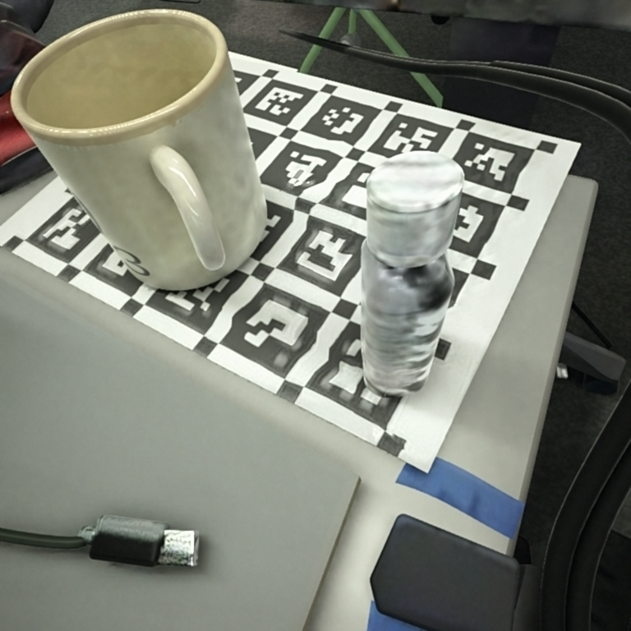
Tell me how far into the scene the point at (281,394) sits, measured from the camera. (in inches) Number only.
7.9
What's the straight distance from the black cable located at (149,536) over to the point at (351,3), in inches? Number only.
18.0
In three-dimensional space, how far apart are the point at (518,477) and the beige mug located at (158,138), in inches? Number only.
7.1
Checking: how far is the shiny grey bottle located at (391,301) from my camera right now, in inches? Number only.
5.4
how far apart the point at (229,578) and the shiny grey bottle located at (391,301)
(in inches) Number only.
4.3
